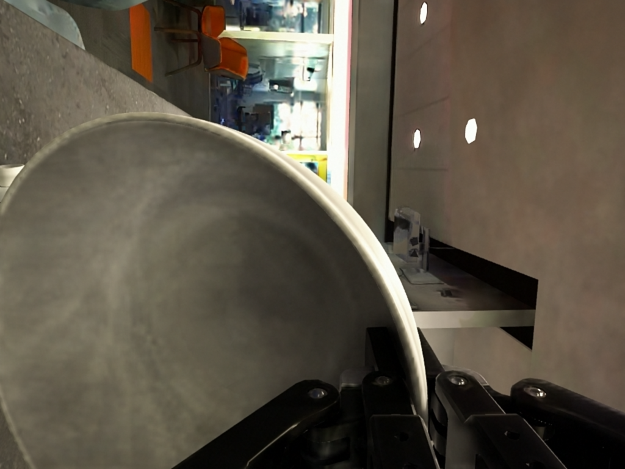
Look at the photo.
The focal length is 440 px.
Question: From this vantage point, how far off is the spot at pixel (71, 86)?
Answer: 34.5 centimeters

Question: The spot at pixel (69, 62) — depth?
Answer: 34.2 centimeters

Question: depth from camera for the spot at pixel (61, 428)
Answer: 19.1 centimeters

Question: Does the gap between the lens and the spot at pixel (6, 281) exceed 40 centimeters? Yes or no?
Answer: no

